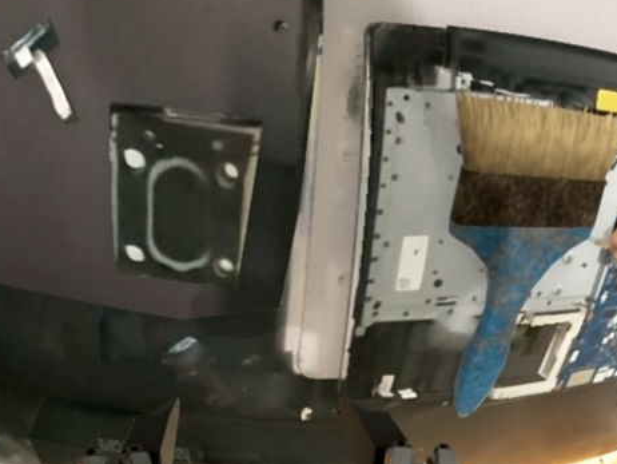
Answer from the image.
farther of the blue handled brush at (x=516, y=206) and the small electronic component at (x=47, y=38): blue handled brush
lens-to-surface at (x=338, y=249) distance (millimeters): 258
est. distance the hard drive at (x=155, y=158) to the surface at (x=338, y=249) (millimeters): 109
